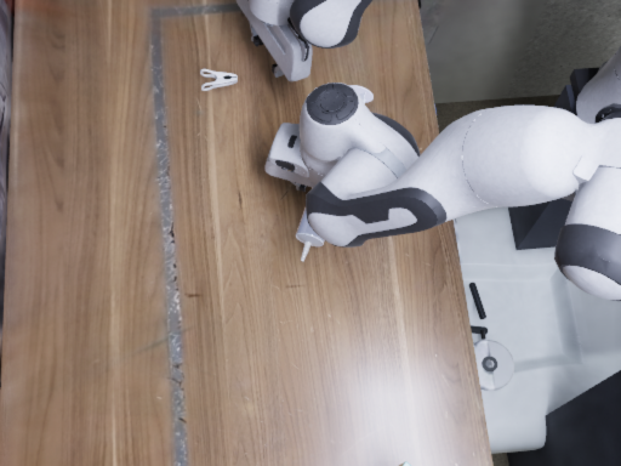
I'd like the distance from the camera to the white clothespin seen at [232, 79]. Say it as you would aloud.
One hundred fifty-one centimetres.
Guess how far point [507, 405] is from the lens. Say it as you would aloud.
One hundred eighty-one centimetres.
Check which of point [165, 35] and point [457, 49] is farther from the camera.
Point [457, 49].
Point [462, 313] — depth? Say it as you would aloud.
One hundred thirty-eight centimetres.
